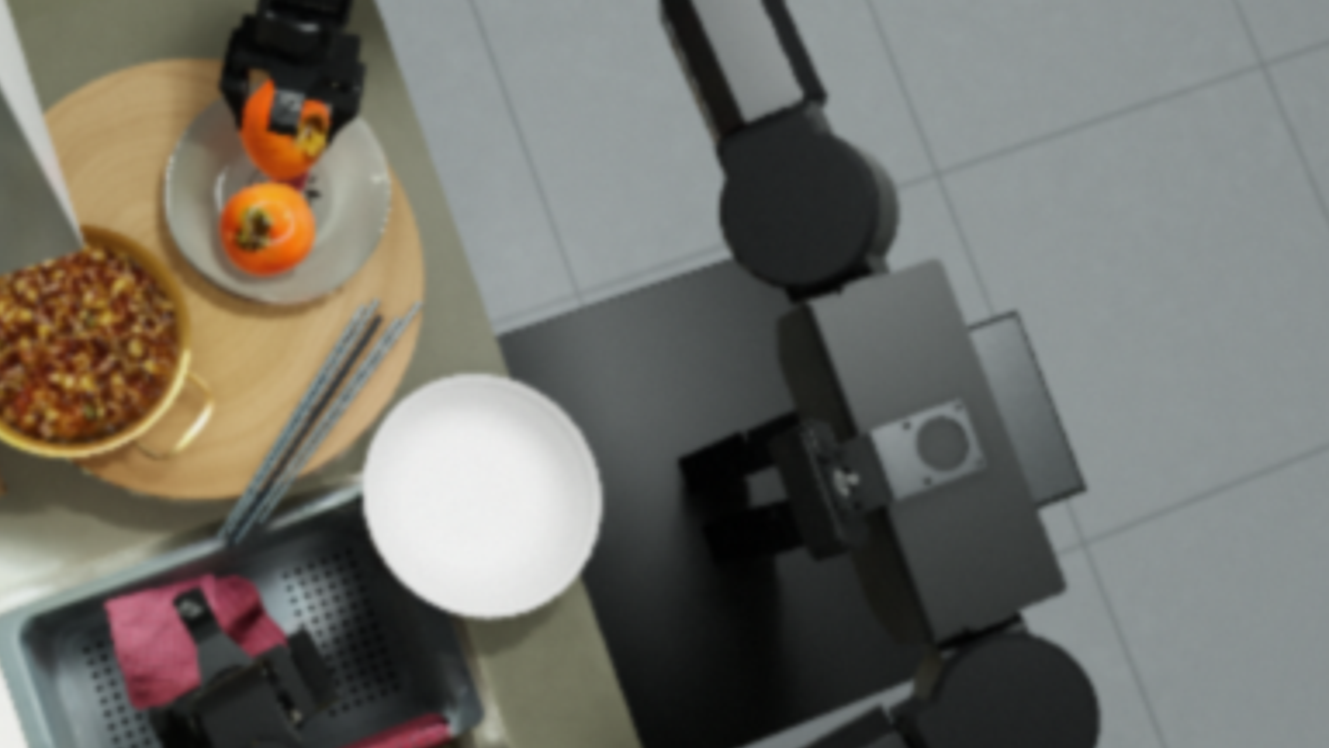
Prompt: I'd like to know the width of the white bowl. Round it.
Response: 0.2m

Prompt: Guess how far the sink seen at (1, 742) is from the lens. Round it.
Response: 1.6m

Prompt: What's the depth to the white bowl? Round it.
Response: 1.7m

